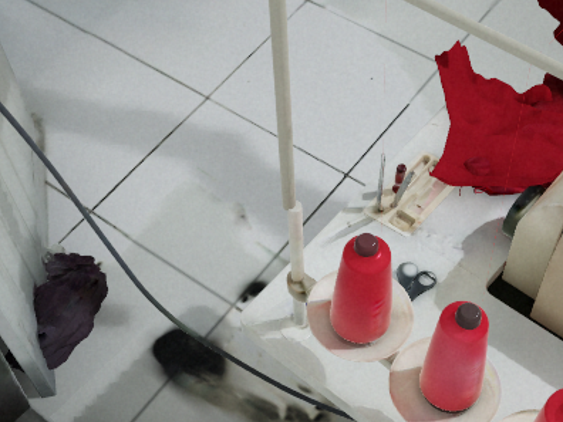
From the camera's point of view, which is nearer: point 213,193 or the red thread cone at pixel 442,380?
A) the red thread cone at pixel 442,380
B) point 213,193
A
Judge whether point 167,377 lies more than 1.4 m away from the camera.
A) No
B) Yes
B
Quick one: depth of the scissors at pixel 413,274?
A) 5.71 m
B) 2.71 m
C) 1.29 m
D) 12.00 m
C
What distance separates point 159,370 from the camera?
A) 1.12 m
B) 2.08 m
B
Give me the range from the camera to point 451,84.
A) 5.32 m
B) 2.19 m
C) 1.41 m
D) 3.41 m
C
Looking at this photo, what's the depth of point 529,367?
A) 1.21 m
B) 0.68 m
A
Let me check the distance from point 529,367 to the red thread cone at pixel 442,380.
A) 0.47 m
B) 0.87 m
C) 0.26 m
C
Let me know the depth of point 354,201.
A) 1.37 m
B) 2.92 m
A
